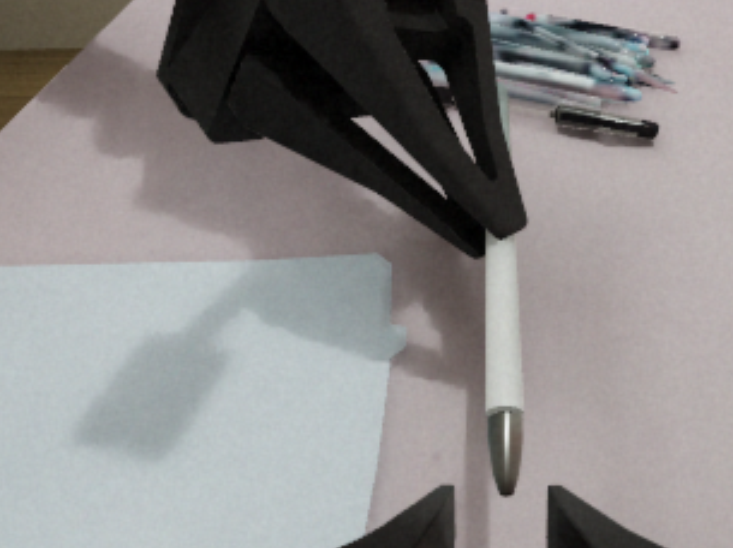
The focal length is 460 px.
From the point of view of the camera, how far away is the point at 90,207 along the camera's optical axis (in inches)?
11.94

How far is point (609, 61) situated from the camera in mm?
251

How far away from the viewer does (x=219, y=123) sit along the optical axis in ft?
0.50

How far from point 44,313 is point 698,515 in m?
0.28

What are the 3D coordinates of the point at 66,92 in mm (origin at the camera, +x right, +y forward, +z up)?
(-183, 392, 122)

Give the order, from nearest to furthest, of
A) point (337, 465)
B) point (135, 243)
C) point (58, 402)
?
1. point (337, 465)
2. point (58, 402)
3. point (135, 243)

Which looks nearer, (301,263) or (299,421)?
(299,421)

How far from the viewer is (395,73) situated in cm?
11.0

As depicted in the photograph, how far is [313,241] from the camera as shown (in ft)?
0.82

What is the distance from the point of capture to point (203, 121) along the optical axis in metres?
0.15

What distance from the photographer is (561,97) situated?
0.28 m

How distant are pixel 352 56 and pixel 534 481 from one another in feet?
0.47

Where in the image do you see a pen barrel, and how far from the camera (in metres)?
[501,275], 0.115 metres

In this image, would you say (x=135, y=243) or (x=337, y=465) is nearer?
(x=337, y=465)

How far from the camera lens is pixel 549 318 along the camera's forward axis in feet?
0.61

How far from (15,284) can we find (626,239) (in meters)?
0.29

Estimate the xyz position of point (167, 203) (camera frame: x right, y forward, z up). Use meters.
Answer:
(-0.094, 0.293, 0.037)

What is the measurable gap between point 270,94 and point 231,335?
12.0cm
